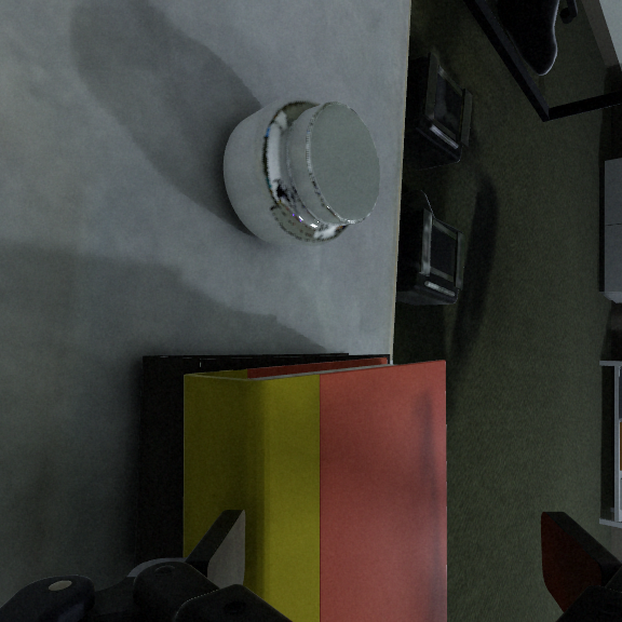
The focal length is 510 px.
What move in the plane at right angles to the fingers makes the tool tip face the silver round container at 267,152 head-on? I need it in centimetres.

left 5.5 / up 15.2

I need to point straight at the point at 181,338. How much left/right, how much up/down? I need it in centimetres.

left 9.9 / up 6.1

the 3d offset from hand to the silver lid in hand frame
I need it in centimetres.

left 2.5 / up 15.1 / forward 8.6

